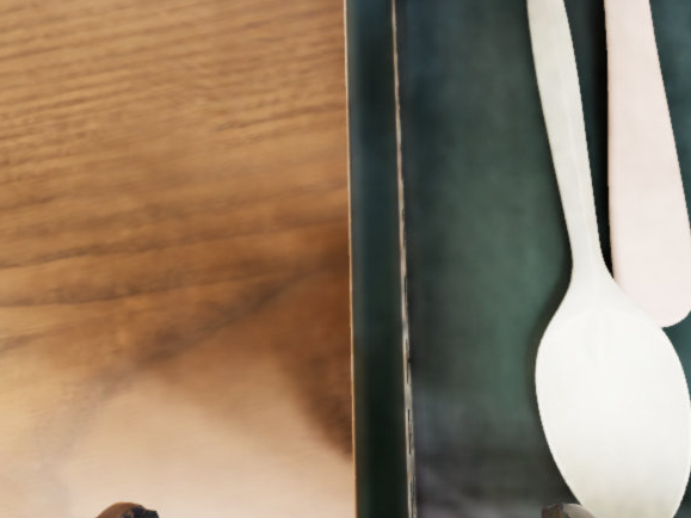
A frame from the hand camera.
> Can you tell me which is farther away, the point at column 121, row 509 or the point at column 180, row 415?
the point at column 180, row 415
> What's the distance from my viewpoint to the point at column 375, row 185?
118 millimetres
> For this image, is the white spoon at column 639, row 472 less than 72 millimetres away from the camera? Write 1 for yes and 0 for no.
0
> I'd like the distance from the camera to the point at column 666, row 90.
211 millimetres
> does the point at column 674, row 203 sit further than 100 millimetres away from the lens
Write 1 for yes and 0 for no.
1
